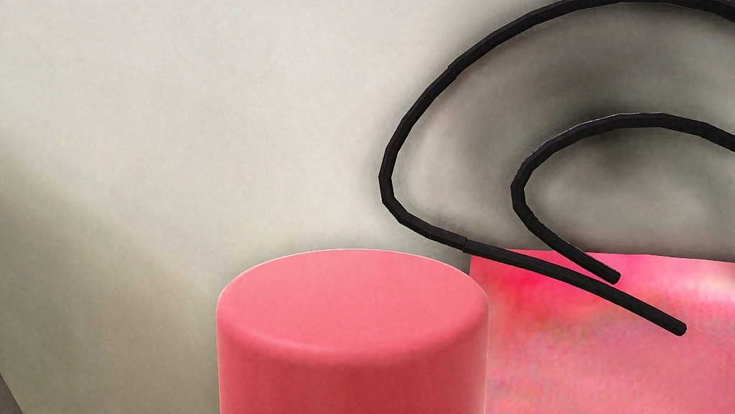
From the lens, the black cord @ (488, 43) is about 10cm away.
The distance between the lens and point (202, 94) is 11cm.
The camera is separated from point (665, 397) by 10cm.
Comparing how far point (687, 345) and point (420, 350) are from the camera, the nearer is point (420, 350).
